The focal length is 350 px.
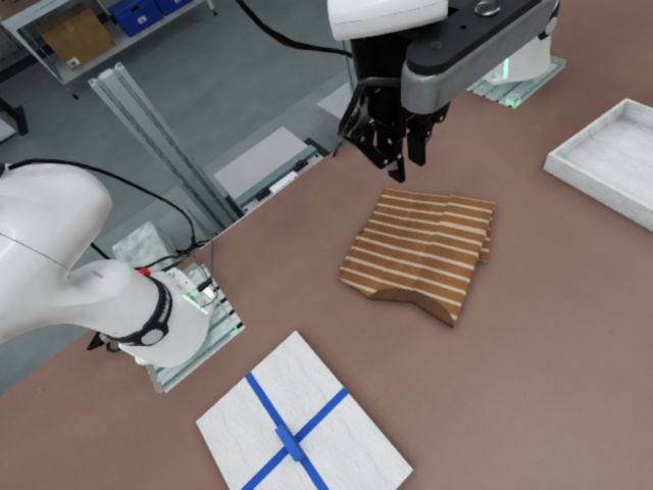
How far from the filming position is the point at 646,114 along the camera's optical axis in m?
0.72

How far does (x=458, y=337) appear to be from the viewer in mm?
607

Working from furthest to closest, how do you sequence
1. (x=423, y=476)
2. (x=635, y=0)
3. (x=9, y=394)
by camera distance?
(x=635, y=0), (x=9, y=394), (x=423, y=476)

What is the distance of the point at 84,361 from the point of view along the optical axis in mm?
783

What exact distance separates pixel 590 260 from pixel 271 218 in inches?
26.20

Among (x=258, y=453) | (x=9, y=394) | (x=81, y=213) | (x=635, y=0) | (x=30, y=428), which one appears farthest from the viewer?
(x=635, y=0)

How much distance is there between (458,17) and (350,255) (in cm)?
56.1

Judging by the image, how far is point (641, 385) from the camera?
507 millimetres

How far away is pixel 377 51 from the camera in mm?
256

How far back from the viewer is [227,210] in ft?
3.74

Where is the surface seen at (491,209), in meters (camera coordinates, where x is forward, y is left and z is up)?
(0.708, -0.336, 0.072)

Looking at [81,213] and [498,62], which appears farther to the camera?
[81,213]

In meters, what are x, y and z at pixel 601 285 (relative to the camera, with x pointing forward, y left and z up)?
(0.594, -0.470, -0.069)

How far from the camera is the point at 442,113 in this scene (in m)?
0.35

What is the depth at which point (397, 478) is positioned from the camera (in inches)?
19.85

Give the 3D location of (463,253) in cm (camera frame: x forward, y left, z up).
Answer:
(66.6, -26.3, -1.7)

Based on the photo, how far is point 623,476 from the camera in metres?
0.46

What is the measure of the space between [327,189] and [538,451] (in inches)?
25.77

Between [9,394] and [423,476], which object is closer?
[423,476]

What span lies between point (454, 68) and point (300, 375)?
0.55 metres

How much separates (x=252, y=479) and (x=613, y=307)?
0.65 m

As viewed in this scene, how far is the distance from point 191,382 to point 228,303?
0.17m

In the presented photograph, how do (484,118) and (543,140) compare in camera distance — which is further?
(484,118)
